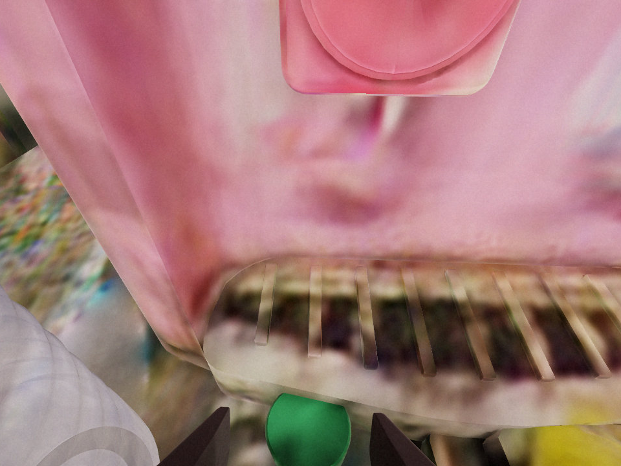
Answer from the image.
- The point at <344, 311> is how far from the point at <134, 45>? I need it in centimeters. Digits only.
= 11.2
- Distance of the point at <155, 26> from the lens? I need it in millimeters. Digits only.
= 76
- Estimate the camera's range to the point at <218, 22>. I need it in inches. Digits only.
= 3.4
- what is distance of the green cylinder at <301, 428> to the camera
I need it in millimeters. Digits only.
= 114
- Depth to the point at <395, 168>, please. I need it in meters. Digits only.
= 0.128
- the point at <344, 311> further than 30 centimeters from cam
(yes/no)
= no
